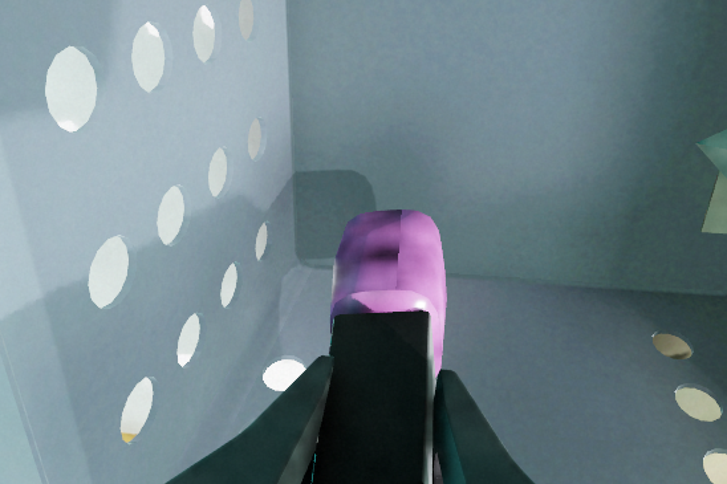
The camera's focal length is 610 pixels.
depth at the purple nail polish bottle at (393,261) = 0.130 m.
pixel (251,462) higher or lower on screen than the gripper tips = Lower.
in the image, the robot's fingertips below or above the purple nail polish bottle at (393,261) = Below.
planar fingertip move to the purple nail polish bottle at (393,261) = Right: 0.000 m, up: 0.014 m.
